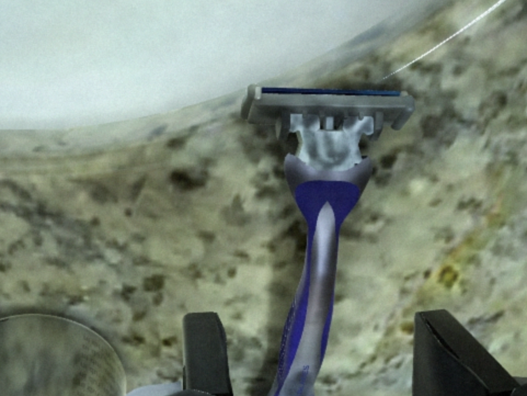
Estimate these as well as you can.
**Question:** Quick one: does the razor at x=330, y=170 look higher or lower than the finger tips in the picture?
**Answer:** higher

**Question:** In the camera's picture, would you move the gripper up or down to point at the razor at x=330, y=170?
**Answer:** up

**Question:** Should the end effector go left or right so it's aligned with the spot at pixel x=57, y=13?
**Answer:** left

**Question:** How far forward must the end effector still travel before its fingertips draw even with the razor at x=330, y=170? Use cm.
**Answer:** ~2.5 cm

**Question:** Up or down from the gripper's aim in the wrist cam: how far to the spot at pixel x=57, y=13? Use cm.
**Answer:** 6.8 cm up

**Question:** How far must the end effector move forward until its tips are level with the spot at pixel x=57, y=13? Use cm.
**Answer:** ~10.9 cm

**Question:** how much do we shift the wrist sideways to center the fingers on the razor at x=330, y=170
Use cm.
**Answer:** 0.8 cm right

